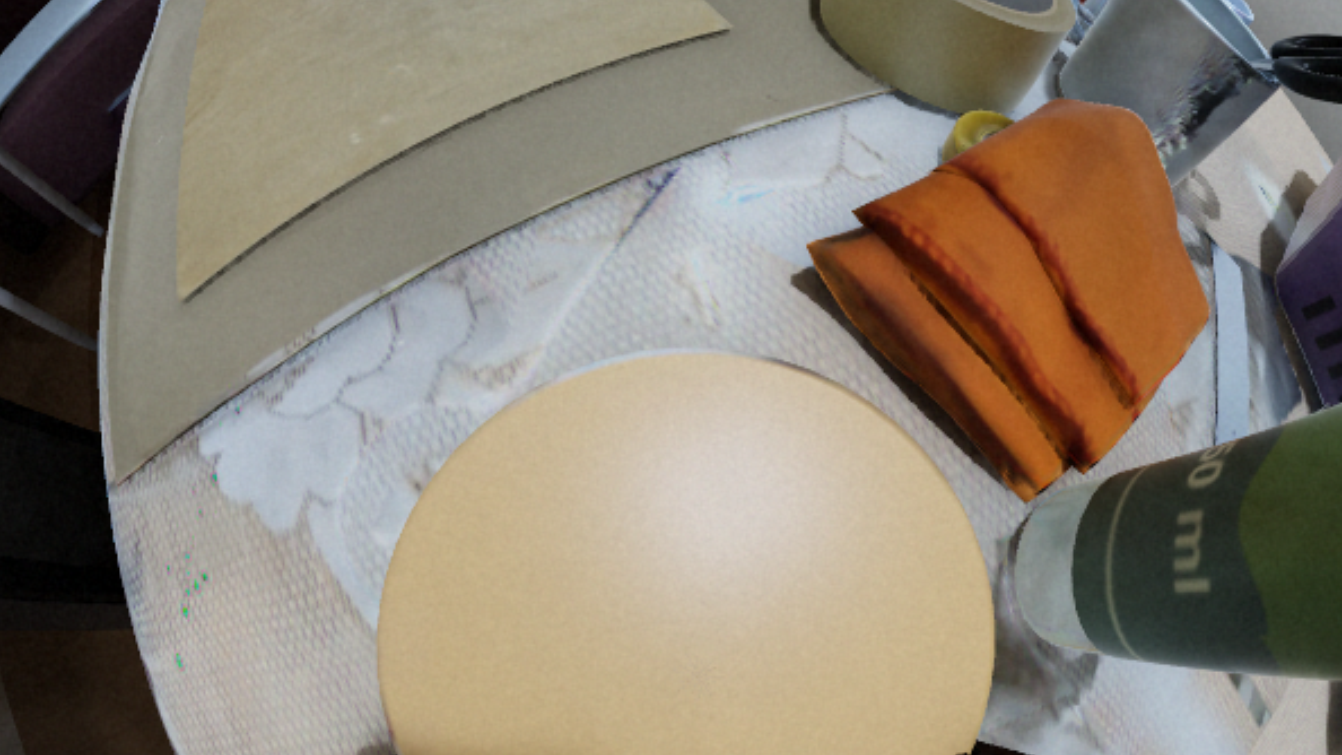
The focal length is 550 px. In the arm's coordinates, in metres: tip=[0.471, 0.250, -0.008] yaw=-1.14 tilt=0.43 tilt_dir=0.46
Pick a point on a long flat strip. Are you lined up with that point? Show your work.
Long flat strip: at (1221, 263)
Where the gripper would land: (680, 683)
Gap right in the picture ~ 0.257 m
Gap up in the picture ~ 0.138 m
Picture right, in the arm's axes = (cos(yaw), sin(yaw)) = (cos(-1.14), sin(-1.14)) = (0.418, -0.909)
Picture up, in the arm's axes = (-sin(yaw), cos(yaw)) = (0.909, 0.418)
Move = gap right * picture right + gap up * picture up = 0.257 * (0.418, -0.909) + 0.138 * (0.909, 0.418) = (0.233, -0.176) m
Target = tip + move = (0.471, 0.250) + (0.233, -0.176) = (0.704, 0.074) m
Length of the move = sqrt(0.233**2 + (-0.176)**2) = 0.292 m
Lined up (within 0.02 m)? 0.292 >= 0.02, so no
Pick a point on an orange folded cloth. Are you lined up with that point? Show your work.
Orange folded cloth: at (986, 263)
Where the gripper would land: (680, 683)
Gap right in the picture ~ 0.077 m
Gap up in the picture ~ 0.099 m
Picture right, in the arm's axes = (cos(yaw), sin(yaw)) = (cos(-1.14), sin(-1.14)) = (0.418, -0.909)
Picture up, in the arm's axes = (-sin(yaw), cos(yaw)) = (0.909, 0.418)
Move = gap right * picture right + gap up * picture up = 0.077 * (0.418, -0.909) + 0.099 * (0.909, 0.418) = (0.122, -0.029) m
Target = tip + move = (0.471, 0.250) + (0.122, -0.029) = (0.593, 0.221) m
Length of the move = sqrt(0.122**2 + (-0.029)**2) = 0.125 m
Lined up (within 0.02 m)? 0.125 >= 0.02, so no
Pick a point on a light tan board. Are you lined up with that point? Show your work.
Light tan board: at (308, 10)
Where the gripper would land: (680, 683)
Gap right in the picture ~ -0.181 m
Gap up in the picture ~ 0.278 m
Picture right, in the arm's axes = (cos(yaw), sin(yaw)) = (cos(-1.14), sin(-1.14)) = (0.418, -0.909)
Picture up, in the arm's axes = (-sin(yaw), cos(yaw)) = (0.909, 0.418)
Move = gap right * picture right + gap up * picture up = -0.181 * (0.418, -0.909) + 0.278 * (0.909, 0.418) = (0.177, 0.281) m
Target = tip + move = (0.471, 0.250) + (0.177, 0.281) = (0.648, 0.531) m
Length of the move = sqrt(0.177**2 + 0.281**2) = 0.332 m
Lined up (within 0.02 m)? 0.332 >= 0.02, so no
